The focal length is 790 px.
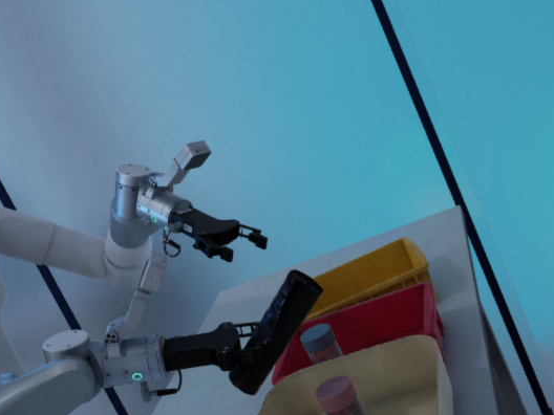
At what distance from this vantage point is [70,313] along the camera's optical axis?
2177mm

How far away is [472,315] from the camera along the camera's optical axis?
47.96 inches

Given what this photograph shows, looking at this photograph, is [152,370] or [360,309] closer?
[152,370]

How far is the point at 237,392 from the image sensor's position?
132.9cm

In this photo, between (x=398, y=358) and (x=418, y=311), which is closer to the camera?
(x=398, y=358)

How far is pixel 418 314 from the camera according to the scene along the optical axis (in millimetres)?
1238

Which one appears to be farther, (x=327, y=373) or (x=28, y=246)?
(x=28, y=246)

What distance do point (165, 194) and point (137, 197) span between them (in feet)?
0.161

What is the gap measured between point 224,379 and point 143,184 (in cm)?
38.1

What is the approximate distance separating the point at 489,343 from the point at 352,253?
1.197ft

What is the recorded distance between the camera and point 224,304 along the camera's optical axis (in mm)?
1786

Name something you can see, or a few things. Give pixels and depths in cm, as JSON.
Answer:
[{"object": "blue cap", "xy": [324, 340], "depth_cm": 117.6}, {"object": "black roll", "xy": [293, 292], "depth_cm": 98.5}, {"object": "pink cap", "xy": [331, 394], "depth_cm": 99.6}]

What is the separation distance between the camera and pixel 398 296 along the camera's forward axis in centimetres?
123.5

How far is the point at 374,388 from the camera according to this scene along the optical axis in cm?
109.4

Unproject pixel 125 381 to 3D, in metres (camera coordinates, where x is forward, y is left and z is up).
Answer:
(1.001, 0.192, -0.221)

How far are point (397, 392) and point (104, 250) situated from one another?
720mm

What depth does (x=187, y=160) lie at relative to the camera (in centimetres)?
119.4

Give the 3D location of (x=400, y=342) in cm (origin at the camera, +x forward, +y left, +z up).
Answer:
(106.8, -16.7, -18.2)
